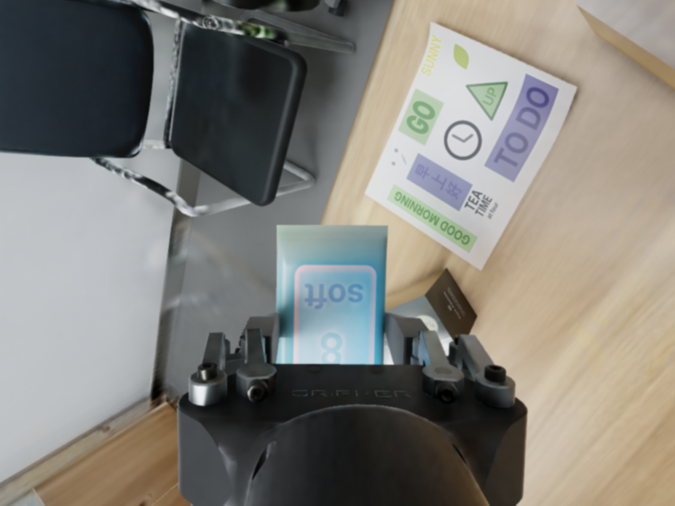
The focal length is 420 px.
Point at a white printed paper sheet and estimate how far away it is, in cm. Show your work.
Pixel: (479, 94)
Edges: (424, 232), (505, 53)
Size in pixels = √((505 − 424)² + (232 − 53)²) = 196 px
Actual size ≈ 18.6 cm
Depth = focal length × actual size / size in pixels = 420 × 18.6 / 196 = 39.9 cm
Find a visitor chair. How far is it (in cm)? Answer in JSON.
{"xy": [14, 100], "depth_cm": 96.7}
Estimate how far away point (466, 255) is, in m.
0.44
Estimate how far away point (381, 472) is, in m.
0.07
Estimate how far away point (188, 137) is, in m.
1.23
